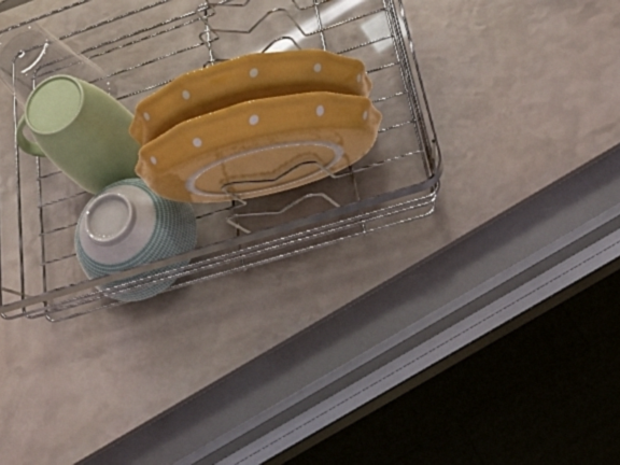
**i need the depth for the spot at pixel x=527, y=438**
1431 millimeters

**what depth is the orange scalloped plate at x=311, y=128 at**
657 millimeters

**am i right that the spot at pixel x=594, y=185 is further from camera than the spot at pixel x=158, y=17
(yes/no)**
no

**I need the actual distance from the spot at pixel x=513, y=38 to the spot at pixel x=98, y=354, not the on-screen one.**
463 millimeters

